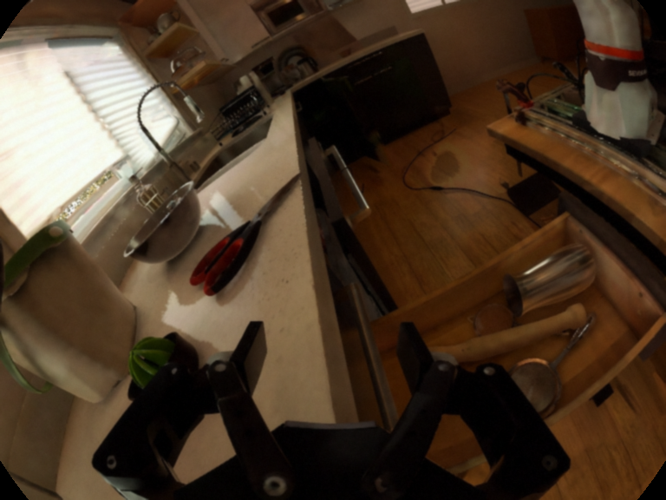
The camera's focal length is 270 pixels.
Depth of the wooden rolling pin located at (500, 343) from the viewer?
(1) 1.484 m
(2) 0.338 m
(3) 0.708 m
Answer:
(2) 0.338 m
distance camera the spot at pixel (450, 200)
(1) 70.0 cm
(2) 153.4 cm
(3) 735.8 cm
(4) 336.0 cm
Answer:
(2) 153.4 cm
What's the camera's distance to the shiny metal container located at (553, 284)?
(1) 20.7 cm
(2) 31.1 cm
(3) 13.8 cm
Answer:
(2) 31.1 cm
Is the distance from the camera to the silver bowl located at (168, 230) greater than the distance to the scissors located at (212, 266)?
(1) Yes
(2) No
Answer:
(1) Yes
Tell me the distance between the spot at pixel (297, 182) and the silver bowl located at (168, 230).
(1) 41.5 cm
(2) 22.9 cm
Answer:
(2) 22.9 cm
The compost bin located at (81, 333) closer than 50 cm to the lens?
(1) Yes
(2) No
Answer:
(1) Yes
